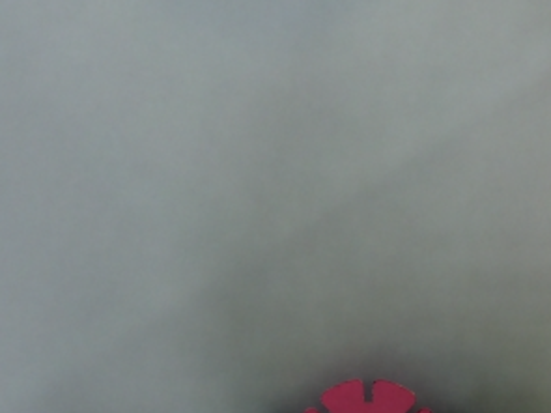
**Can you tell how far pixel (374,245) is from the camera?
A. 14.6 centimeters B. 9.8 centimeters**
A. 14.6 centimeters

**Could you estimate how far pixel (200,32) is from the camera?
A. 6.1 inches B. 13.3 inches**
A. 6.1 inches

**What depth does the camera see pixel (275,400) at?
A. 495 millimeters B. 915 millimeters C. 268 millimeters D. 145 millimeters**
D. 145 millimeters

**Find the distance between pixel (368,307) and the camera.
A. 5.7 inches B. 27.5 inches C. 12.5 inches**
A. 5.7 inches

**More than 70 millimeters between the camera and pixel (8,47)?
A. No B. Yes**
B. Yes

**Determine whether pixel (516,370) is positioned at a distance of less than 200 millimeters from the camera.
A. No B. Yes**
B. Yes

